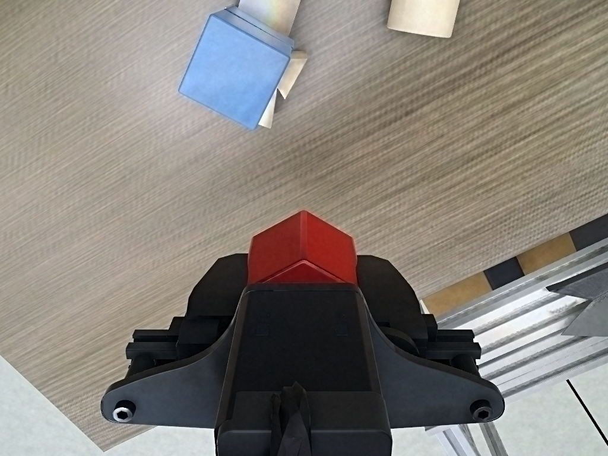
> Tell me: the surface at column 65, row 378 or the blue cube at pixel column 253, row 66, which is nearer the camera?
The blue cube at pixel column 253, row 66.
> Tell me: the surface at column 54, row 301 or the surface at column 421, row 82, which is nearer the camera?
The surface at column 421, row 82.
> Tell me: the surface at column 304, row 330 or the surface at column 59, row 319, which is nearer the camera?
The surface at column 304, row 330.
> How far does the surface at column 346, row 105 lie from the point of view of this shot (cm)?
Around 27.9 centimetres.
